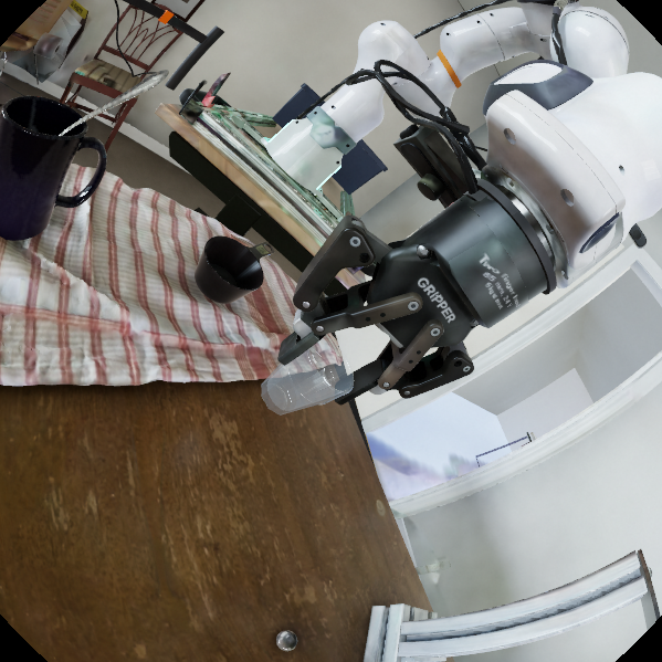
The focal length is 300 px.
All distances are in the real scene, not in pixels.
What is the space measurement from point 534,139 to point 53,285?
0.30m

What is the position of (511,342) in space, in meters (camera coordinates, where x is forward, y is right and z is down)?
(1.457, 0.996, 0.061)

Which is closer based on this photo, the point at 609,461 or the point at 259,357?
the point at 259,357

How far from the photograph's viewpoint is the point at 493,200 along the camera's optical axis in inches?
5.00

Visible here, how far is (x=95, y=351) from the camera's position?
0.596ft

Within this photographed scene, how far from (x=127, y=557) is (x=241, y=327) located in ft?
0.85

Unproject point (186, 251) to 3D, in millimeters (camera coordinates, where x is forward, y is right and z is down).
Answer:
(324, -174, -96)

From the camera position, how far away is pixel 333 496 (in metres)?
0.30

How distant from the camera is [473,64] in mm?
357

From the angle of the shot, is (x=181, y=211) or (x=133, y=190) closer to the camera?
(x=133, y=190)

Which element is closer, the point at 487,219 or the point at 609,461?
the point at 487,219

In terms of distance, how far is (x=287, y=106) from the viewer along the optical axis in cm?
94.1

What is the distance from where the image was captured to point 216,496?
0.20 m

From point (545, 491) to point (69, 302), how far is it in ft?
5.73

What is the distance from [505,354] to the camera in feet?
4.78

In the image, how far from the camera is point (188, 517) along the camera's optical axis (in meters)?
0.17

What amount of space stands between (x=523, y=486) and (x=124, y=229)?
68.39 inches
